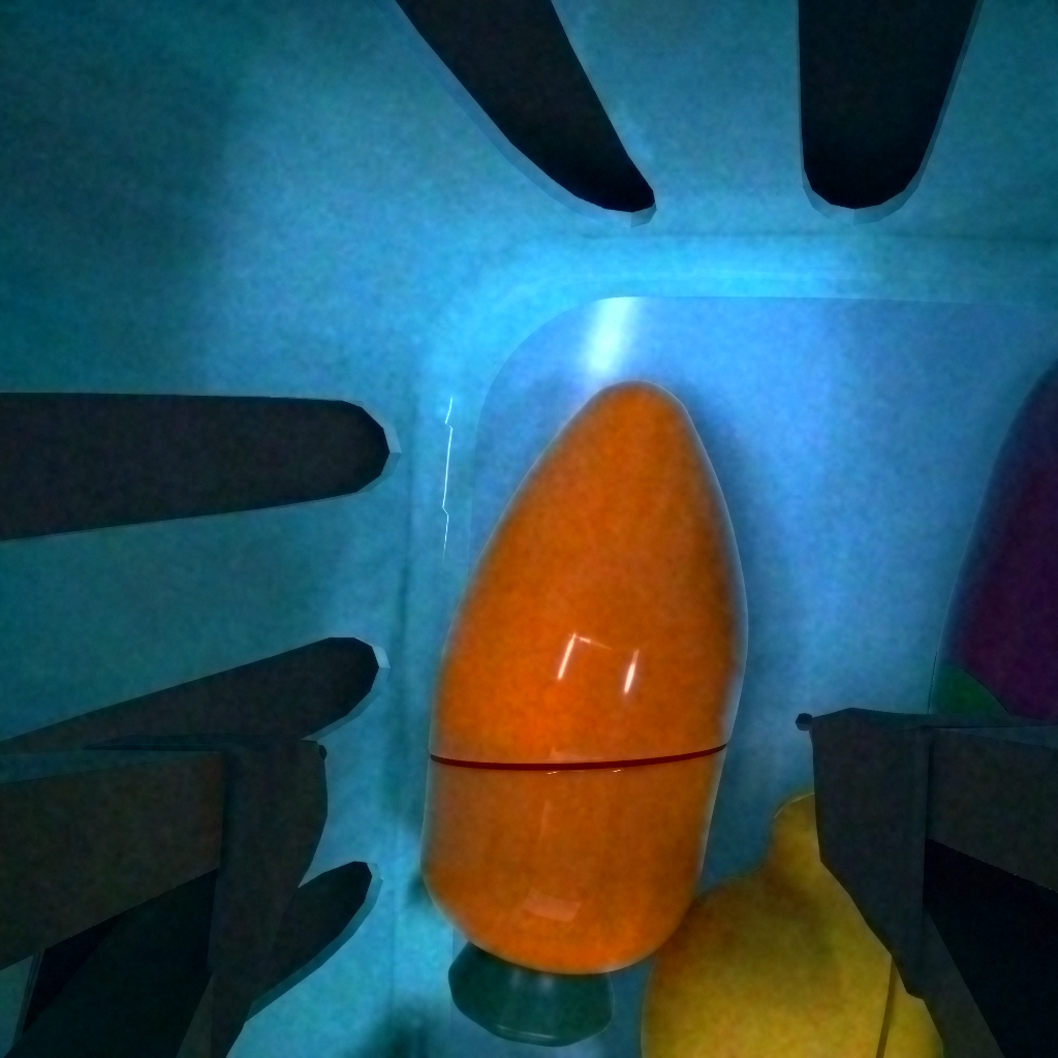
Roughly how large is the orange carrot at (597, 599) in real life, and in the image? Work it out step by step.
Real size ≈ 4.4 cm
Endpoints: (580, 762), (622, 381)
Apparent size = √((622 - 580)² + (762 - 381)²) = 383 px
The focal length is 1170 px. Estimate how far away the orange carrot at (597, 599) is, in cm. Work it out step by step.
Distance from the camera = focal length × real size / apparent size = 1170 × 4.4 / 383 = 13.4 cm
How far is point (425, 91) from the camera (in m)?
0.11
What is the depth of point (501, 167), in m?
0.13
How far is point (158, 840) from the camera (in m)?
0.08
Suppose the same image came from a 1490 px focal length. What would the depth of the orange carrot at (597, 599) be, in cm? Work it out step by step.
Distance from the camera = focal length × real size / apparent size = 1490 × 4.4 / 383 = 17.1 cm
